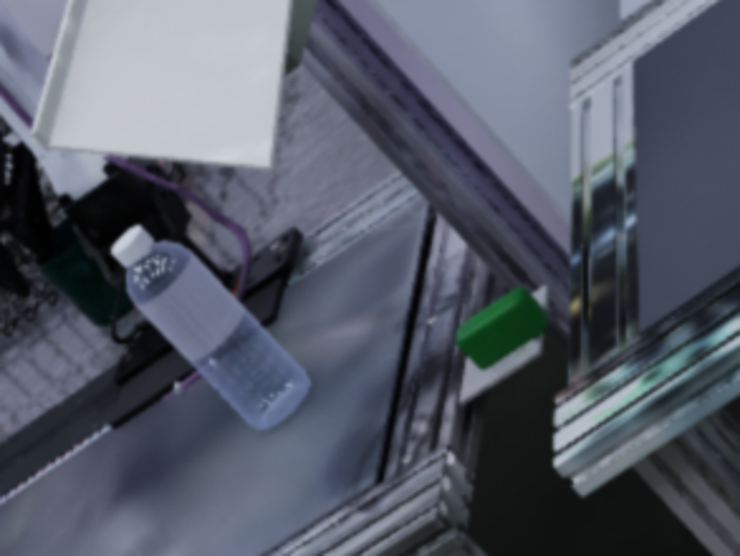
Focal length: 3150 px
Question: the depth at the water bottle at (160, 281)?
[A] 4 feet
[B] 8 feet
Answer: B

Question: What distance is the metal wire dish rack at (8, 241) from the camera at?
[A] 3 feet
[B] 18 feet
[C] 10 feet
[D] 5 feet
Answer: C

Question: Estimate how far from the lens the point at (483, 289) is.
[A] 4 feet
[B] 8 feet
[C] 2 feet
[D] 16 feet
Answer: B

Question: What's the range from the camera to the point at (324, 183)?
[A] 15 feet
[B] 9 feet
Answer: B

Question: I'd like the distance from the camera to the point at (445, 11).
[A] 8 feet
[B] 2 feet
[C] 4 feet
Answer: A

Question: Depth estimate for the point at (316, 448), please.
[A] 7 feet
[B] 4 feet
[C] 14 feet
[D] 2 feet
Answer: A

